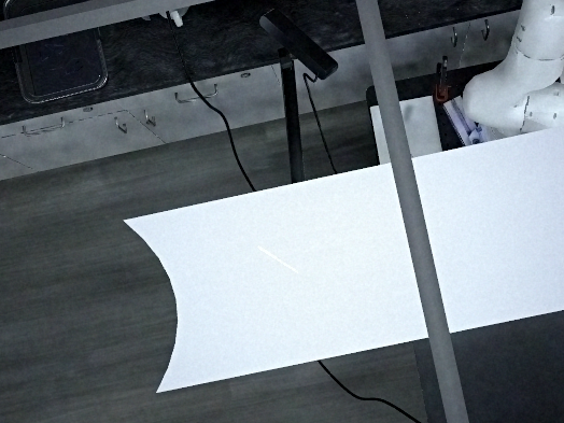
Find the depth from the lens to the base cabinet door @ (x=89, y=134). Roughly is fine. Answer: 329 cm
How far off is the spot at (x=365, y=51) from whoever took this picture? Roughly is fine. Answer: 300 cm
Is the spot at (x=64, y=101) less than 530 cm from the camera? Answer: yes
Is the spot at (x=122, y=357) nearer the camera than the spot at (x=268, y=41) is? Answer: no
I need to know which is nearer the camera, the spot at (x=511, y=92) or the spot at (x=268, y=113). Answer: the spot at (x=511, y=92)
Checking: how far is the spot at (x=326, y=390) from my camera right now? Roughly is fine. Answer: 364 cm
